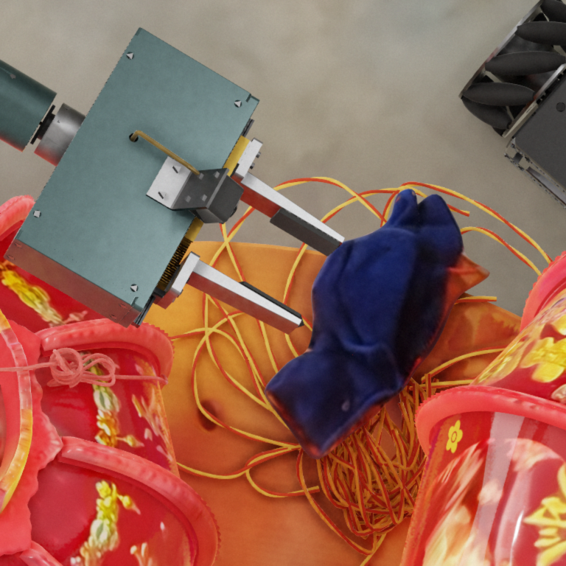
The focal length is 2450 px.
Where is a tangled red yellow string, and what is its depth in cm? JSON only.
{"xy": [359, 473], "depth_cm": 202.4}
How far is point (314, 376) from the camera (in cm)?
199.8
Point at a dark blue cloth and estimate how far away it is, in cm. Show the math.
Position in the image: (330, 382)
Opposite edges: (287, 427), (450, 209)
Apparent size = sqrt((450 - 287)**2 + (427 - 209)**2) = 272 px
Physical size ~ 23.2 cm
Depth = focal length * physical size / apparent size = 2450 * 23.2 / 272 = 209.0 cm
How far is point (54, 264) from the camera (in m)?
1.385
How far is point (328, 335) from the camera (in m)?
2.007
